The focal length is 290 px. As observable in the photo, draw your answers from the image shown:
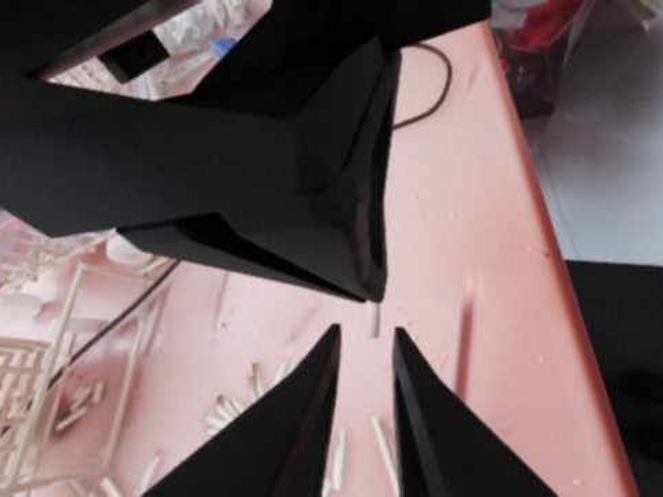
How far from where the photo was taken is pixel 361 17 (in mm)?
60

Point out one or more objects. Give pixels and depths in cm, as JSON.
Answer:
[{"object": "long white stick", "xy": [388, 452], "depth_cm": 16.7}]

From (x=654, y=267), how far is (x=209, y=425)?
2.851 feet

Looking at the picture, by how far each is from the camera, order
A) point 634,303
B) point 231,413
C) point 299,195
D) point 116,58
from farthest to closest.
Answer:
point 634,303 > point 231,413 > point 116,58 > point 299,195

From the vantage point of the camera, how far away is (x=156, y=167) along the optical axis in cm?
4.5

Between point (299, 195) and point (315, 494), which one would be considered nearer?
point (299, 195)

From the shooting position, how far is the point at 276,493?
43mm

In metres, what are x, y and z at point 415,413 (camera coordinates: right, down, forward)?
(0.019, 0.036, 0.061)

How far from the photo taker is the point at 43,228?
65mm

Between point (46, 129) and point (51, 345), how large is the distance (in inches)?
9.50

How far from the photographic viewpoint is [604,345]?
0.54 metres

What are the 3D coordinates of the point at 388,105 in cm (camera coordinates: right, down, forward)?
(1.5, -3.6, 7.1)

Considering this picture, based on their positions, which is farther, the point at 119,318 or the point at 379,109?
the point at 119,318

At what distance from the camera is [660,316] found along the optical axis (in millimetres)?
528

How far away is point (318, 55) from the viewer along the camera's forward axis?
0.213ft

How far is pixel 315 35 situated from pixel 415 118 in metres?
0.20

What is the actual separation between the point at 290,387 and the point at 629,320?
0.81 m

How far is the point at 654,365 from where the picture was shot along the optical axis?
0.51m
